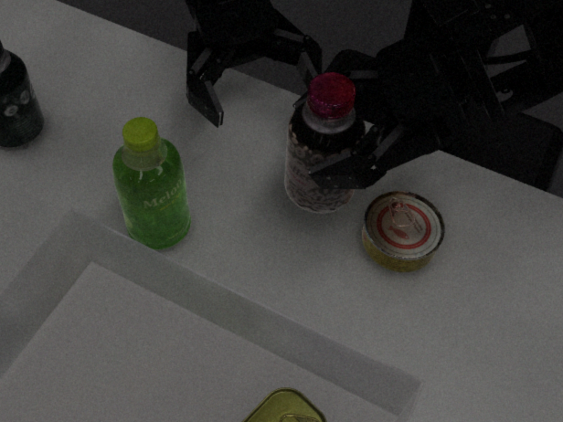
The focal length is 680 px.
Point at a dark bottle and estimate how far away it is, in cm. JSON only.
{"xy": [14, 116], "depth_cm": 71.1}
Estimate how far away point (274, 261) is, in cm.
66.9
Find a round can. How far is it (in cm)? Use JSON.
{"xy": [419, 234], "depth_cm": 65.7}
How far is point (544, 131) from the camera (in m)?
1.515
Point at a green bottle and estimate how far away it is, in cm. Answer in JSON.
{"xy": [146, 184], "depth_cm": 58.9}
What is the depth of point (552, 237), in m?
0.689
